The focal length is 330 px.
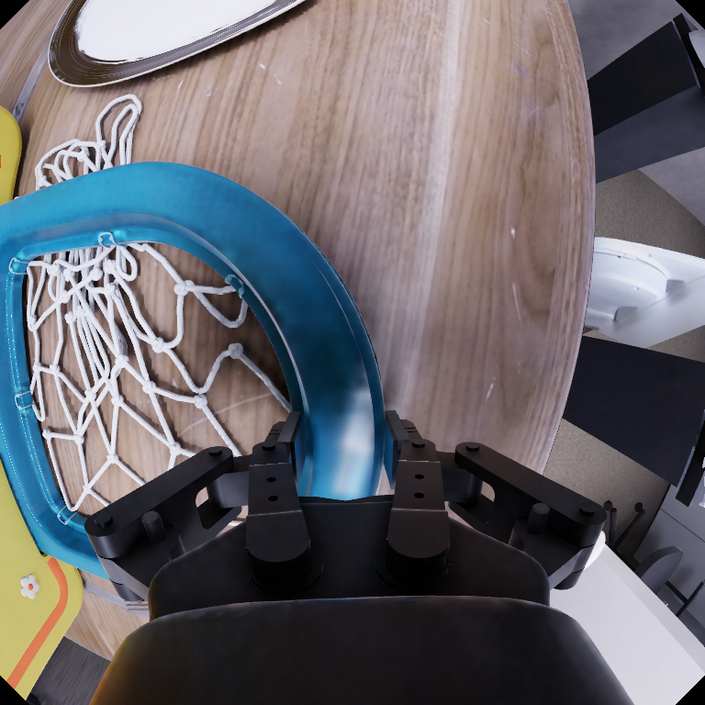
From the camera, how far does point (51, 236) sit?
4.88 inches

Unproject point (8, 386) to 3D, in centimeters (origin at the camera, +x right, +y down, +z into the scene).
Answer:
(-24.0, 2.4, 13.9)

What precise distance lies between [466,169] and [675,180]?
5.923ft

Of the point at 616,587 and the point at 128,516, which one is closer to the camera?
the point at 128,516

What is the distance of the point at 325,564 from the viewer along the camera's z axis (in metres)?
0.057

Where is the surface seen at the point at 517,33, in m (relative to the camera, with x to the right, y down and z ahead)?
(0.121, -0.233, 0.137)

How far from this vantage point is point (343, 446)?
0.136 m

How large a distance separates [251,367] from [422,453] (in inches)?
3.85

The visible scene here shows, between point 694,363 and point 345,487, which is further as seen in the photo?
point 694,363

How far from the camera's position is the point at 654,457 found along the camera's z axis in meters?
0.261

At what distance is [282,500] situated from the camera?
70 mm

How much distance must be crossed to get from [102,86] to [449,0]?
255 millimetres

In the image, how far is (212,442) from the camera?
17.4 cm

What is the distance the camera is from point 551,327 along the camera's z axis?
0.569 ft

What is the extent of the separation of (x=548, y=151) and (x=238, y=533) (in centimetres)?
24.3

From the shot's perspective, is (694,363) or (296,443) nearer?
(296,443)

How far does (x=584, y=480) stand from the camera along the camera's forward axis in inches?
47.80
